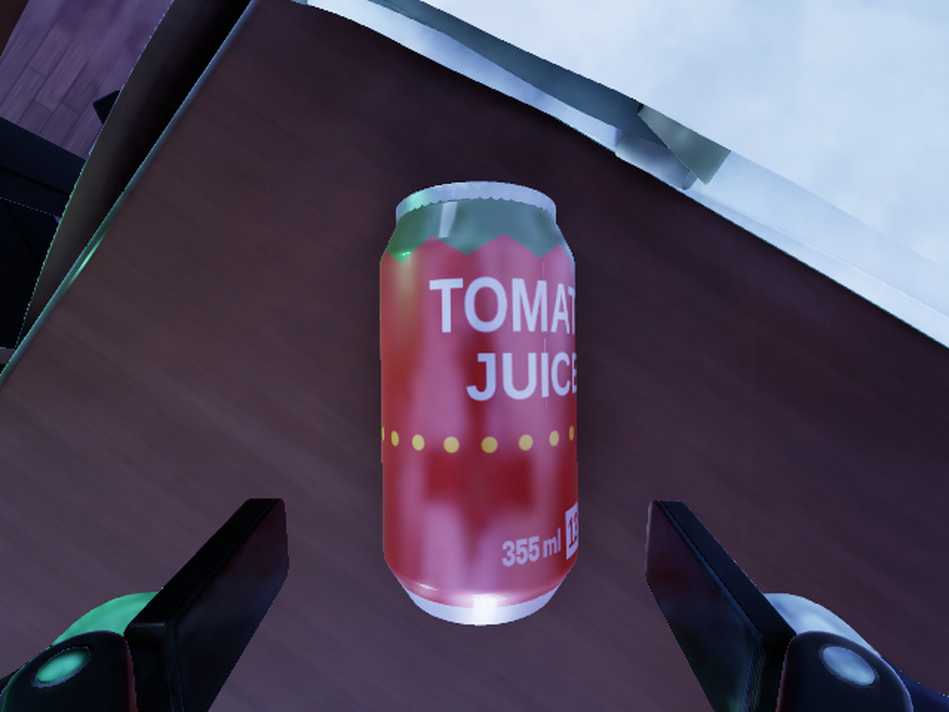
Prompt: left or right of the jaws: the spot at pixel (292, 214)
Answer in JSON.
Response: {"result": "left"}

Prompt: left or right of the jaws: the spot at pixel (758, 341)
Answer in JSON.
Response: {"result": "right"}

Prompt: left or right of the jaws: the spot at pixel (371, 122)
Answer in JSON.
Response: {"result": "left"}

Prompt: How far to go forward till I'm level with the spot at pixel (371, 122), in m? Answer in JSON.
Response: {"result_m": 0.095}

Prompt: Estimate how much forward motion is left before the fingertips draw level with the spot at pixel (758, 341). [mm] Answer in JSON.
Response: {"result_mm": 70}

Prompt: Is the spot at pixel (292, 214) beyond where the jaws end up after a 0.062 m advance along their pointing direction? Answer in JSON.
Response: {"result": true}

